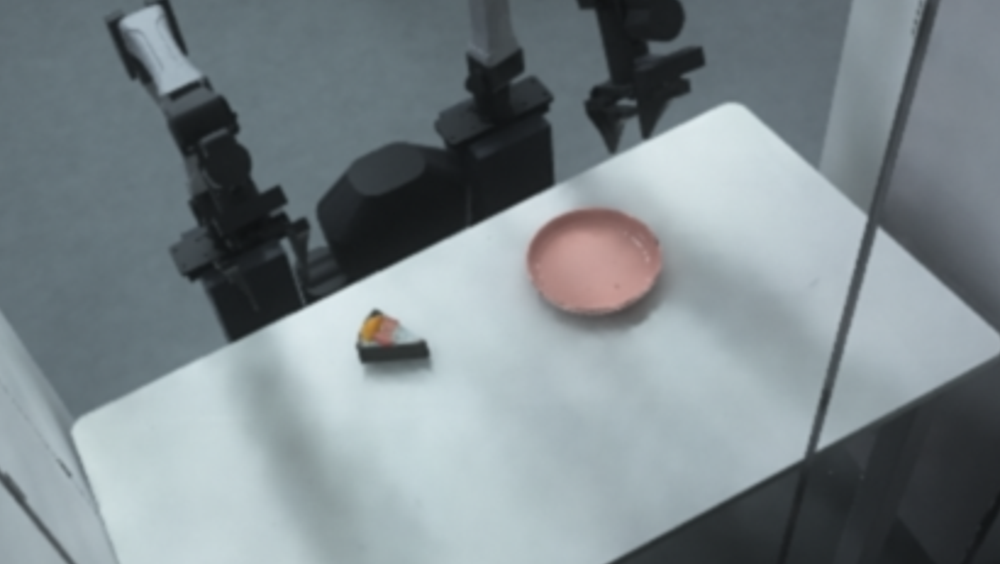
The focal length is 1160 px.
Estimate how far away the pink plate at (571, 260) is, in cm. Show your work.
Actual size ≈ 19.8 cm
Opposite edges: (526, 261), (660, 261)
Apparent size = 660 - 526 = 134 px
Depth = focal length * actual size / apparent size = 1160 * 19.8 / 134 = 171.4 cm
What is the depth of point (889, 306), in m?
1.63
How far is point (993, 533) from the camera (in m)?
2.17
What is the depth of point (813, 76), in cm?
294.5
